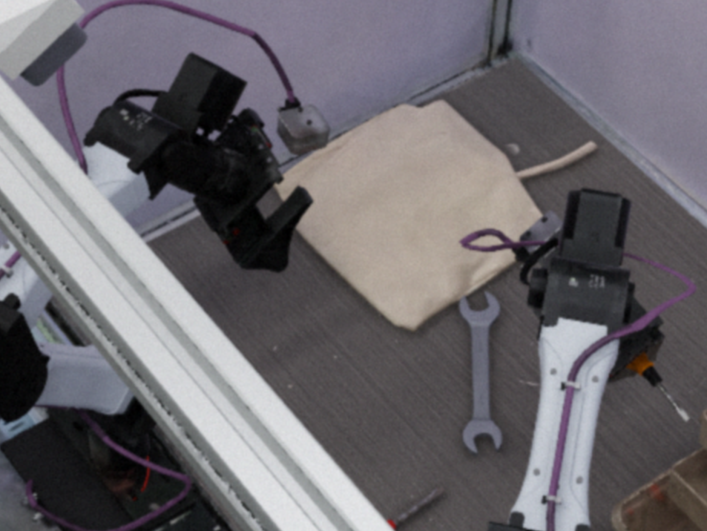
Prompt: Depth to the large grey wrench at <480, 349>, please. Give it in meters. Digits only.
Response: 2.08

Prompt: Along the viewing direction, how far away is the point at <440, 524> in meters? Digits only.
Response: 1.93

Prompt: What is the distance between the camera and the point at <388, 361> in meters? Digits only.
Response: 2.08

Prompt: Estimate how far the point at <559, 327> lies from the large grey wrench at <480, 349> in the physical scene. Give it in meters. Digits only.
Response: 0.62

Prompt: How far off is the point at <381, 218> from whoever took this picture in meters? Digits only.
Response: 2.20

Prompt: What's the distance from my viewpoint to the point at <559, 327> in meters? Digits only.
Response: 1.46

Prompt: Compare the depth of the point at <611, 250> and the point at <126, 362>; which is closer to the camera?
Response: point at <126, 362>

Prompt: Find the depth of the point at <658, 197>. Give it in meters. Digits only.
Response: 2.25

